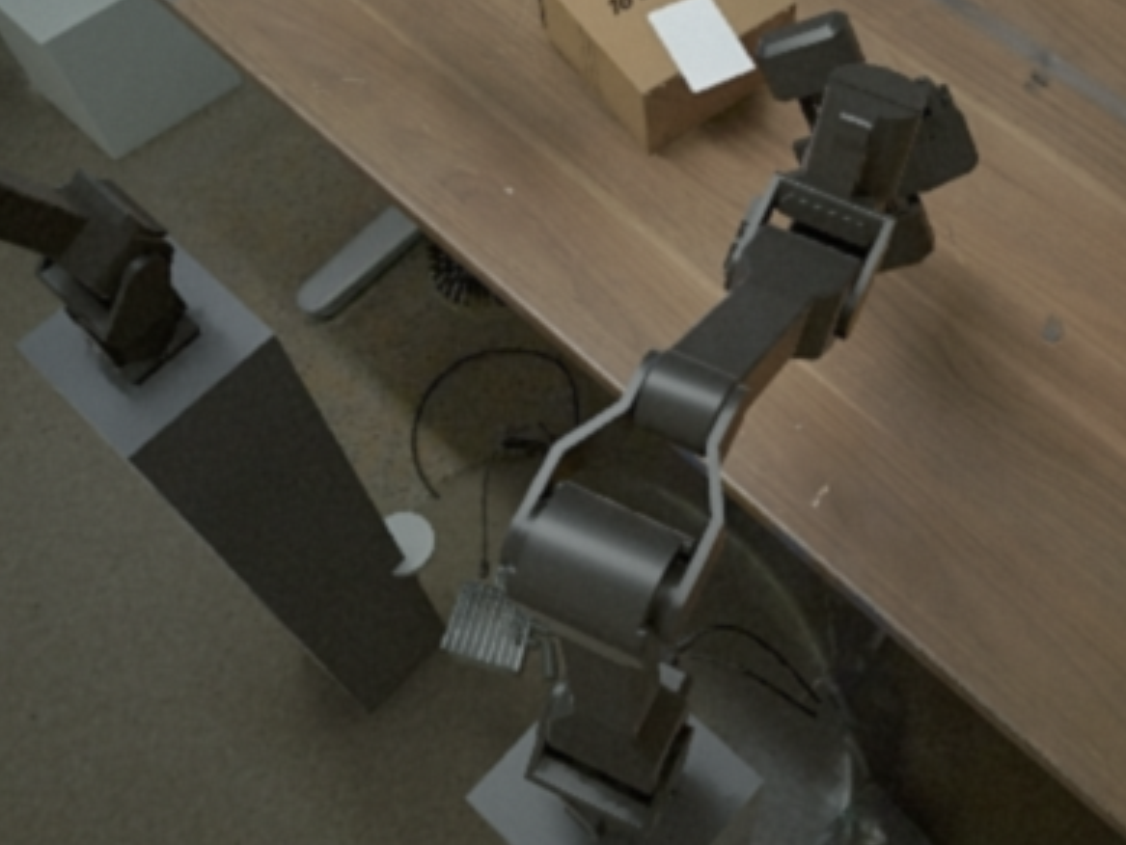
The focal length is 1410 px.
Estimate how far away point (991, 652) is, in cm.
97.9
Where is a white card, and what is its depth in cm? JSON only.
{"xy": [704, 41], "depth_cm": 111.3}
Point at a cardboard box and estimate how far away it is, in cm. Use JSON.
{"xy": [600, 36], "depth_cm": 111.7}
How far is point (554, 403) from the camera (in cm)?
201.4
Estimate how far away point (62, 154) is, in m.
2.205
